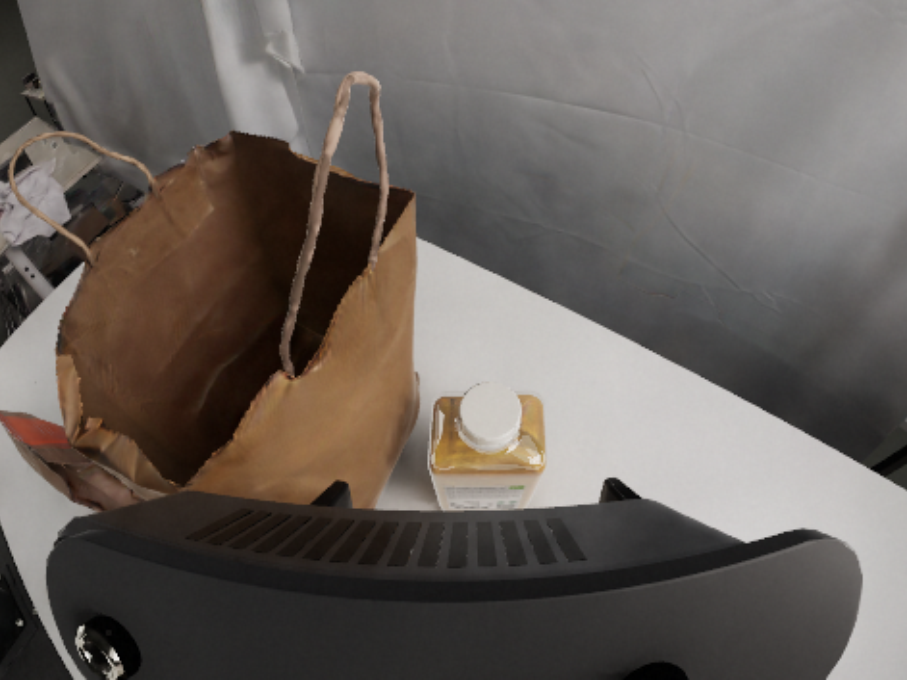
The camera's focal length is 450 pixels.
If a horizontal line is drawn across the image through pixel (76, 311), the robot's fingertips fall below it.
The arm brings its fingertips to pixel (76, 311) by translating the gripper 22.2 cm left, 7.0 cm up and 3.6 cm forward.
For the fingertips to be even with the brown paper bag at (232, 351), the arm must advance 21.0 cm.
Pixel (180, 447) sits 28.4 cm from the gripper's fingertips.
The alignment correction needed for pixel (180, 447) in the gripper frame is 24.1 cm left and 6.7 cm down.
